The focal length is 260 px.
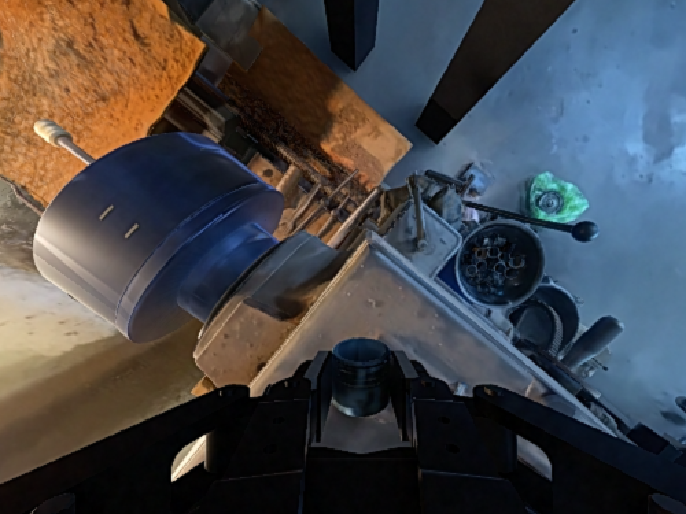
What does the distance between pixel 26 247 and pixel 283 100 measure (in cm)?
75.0

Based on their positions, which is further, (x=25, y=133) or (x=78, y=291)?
(x=25, y=133)

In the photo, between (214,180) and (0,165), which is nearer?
(214,180)

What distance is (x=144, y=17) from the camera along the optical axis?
446 mm

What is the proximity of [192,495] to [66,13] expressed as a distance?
676mm

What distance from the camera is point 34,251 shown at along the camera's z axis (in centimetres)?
21.6

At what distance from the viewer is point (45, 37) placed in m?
0.437

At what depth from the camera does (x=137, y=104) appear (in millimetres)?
485

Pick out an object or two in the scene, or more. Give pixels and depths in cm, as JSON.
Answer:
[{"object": "steel sleeve", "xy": [369, 398], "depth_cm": 11.0}, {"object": "lever handle", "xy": [592, 232], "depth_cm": 45.2}]

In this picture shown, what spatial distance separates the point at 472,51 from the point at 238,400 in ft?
2.937

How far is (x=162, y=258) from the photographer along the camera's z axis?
0.663 ft

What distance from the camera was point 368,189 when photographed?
787 mm

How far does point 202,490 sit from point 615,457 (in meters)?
0.094

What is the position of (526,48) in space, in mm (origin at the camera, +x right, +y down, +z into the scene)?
(414, -461, 545)

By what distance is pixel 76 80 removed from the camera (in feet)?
1.543

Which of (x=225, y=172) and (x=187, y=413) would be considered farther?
(x=225, y=172)

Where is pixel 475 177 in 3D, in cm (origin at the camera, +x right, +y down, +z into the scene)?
(62.0, -35.9, 112.5)

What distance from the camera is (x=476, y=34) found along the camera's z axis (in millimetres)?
606
